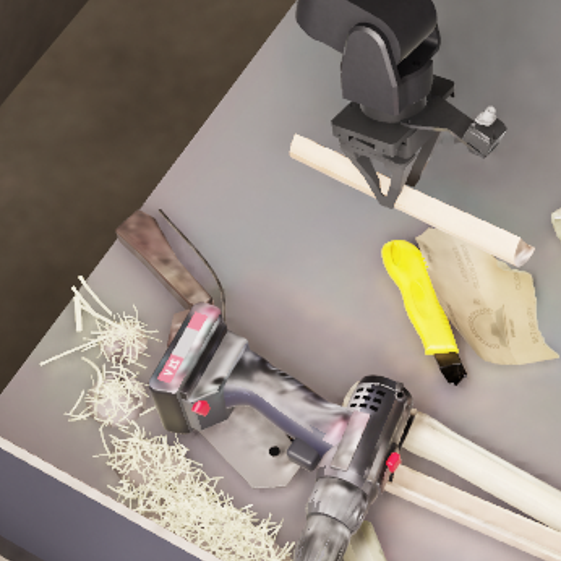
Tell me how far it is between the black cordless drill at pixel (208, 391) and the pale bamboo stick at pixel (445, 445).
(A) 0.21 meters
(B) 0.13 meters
A
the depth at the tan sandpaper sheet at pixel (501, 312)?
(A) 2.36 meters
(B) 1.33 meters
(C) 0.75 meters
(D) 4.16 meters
A
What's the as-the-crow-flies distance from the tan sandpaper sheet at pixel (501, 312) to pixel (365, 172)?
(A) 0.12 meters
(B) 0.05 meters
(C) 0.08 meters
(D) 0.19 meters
D
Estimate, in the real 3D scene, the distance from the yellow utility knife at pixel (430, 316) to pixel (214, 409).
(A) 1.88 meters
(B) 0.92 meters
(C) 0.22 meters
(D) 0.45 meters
C
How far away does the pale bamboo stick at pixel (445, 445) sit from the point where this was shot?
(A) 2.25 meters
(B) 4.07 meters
A
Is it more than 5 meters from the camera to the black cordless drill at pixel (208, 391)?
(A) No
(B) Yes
A
